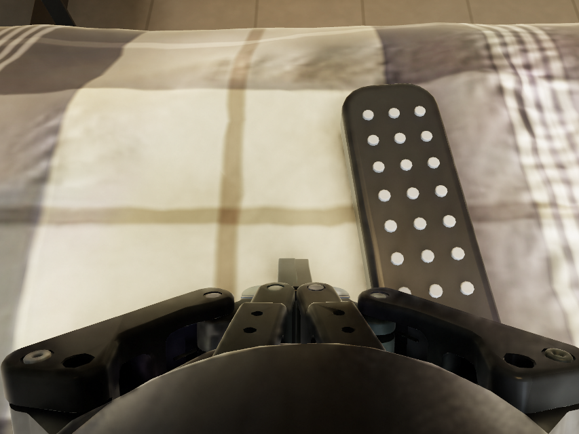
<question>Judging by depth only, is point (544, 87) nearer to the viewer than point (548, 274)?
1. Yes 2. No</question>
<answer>2</answer>
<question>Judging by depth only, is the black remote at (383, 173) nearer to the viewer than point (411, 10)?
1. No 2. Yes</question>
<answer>2</answer>
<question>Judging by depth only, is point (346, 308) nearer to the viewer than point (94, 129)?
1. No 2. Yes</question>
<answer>2</answer>
